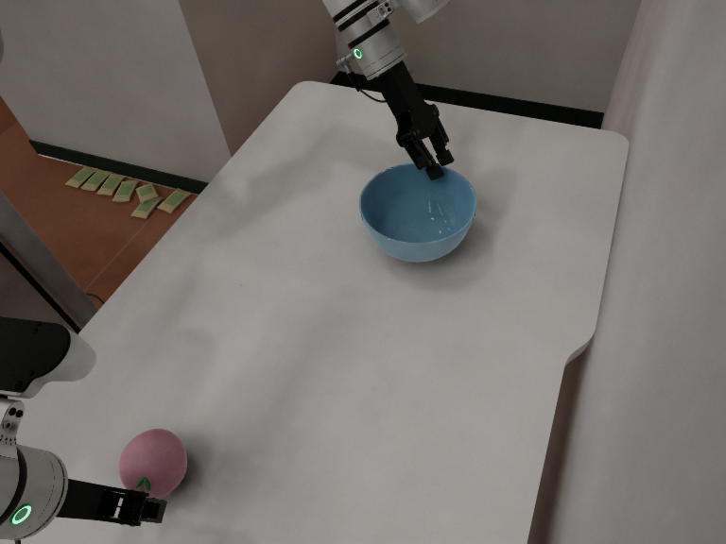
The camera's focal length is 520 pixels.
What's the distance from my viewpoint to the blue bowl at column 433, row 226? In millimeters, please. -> 732 mm
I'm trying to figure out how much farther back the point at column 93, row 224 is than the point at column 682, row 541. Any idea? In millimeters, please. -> 1676 mm
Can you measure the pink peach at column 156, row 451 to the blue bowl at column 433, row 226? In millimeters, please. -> 444 mm
